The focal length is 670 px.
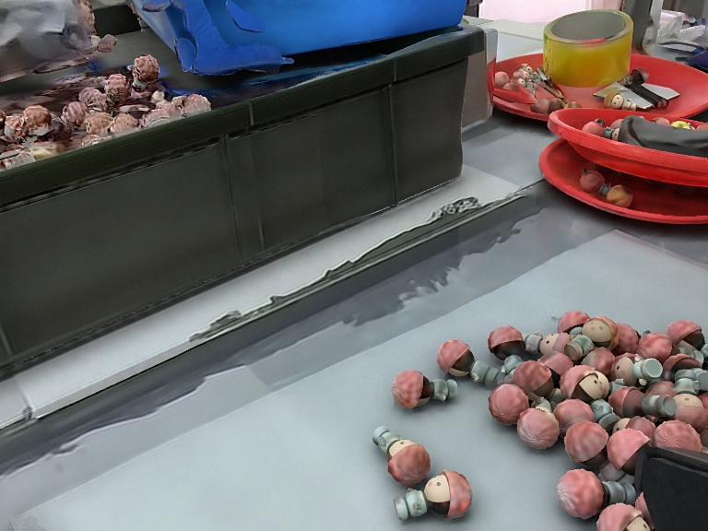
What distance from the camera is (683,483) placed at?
0.237 ft

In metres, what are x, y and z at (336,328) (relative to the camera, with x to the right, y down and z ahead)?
(-0.010, 0.038, 0.402)

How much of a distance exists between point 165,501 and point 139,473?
23 mm

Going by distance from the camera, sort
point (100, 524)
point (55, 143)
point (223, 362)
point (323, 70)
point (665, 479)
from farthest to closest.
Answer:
point (323, 70), point (55, 143), point (223, 362), point (100, 524), point (665, 479)

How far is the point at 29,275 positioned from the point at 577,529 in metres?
0.30

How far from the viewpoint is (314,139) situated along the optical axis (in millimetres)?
462

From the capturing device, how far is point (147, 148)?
37.6cm

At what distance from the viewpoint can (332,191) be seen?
0.49 meters

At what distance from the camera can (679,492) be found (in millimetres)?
73

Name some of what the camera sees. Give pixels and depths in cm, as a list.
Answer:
- yellow tape roll (570, 55): 69.2 cm
- pink haired figurine (413, 465): 29.0 cm

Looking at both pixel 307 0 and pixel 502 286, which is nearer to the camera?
pixel 502 286

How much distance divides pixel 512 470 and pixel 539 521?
28mm

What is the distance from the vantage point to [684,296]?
1.351 ft

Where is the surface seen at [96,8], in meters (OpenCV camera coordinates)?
(-0.261, -0.260, 0.677)

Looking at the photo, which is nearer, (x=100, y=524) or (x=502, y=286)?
(x=100, y=524)

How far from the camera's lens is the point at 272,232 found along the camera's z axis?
0.47 meters

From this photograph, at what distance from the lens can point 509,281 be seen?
43.8 cm

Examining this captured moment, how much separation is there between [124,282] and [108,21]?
40.2 cm
